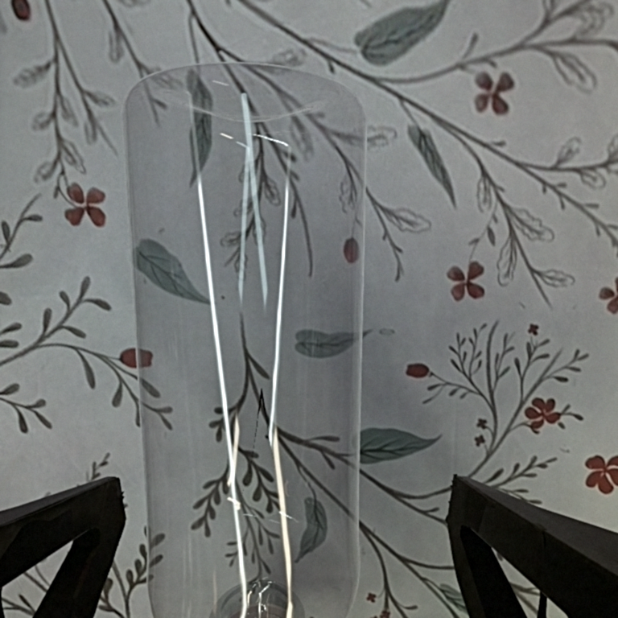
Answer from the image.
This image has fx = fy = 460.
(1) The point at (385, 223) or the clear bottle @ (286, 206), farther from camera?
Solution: Ranking the point at (385, 223) and the clear bottle @ (286, 206) by depth, the farther comes out as the point at (385, 223).
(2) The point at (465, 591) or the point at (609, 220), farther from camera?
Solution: Ranking the point at (465, 591) and the point at (609, 220) by depth, the farther comes out as the point at (609, 220).
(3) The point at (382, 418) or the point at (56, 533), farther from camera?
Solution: Ranking the point at (382, 418) and the point at (56, 533) by depth, the farther comes out as the point at (382, 418).
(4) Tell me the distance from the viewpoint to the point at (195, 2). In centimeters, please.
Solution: From the look of it, the point at (195, 2) is 14.5 cm from the camera.
